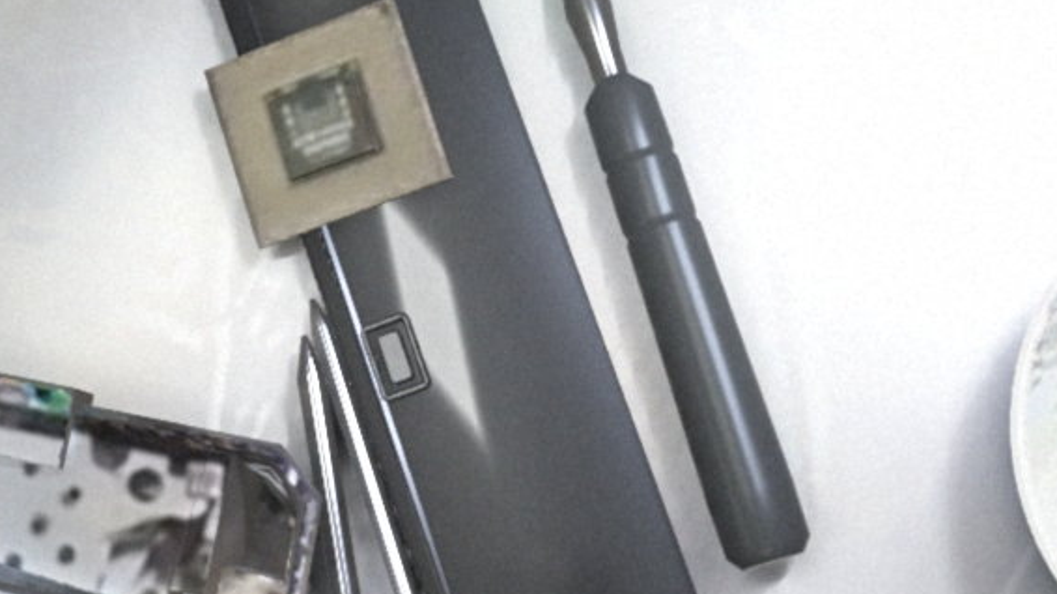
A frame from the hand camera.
How wide does the hand have to open to take the beige cpu chip?
The beige cpu chip: about 3.5 centimeters.
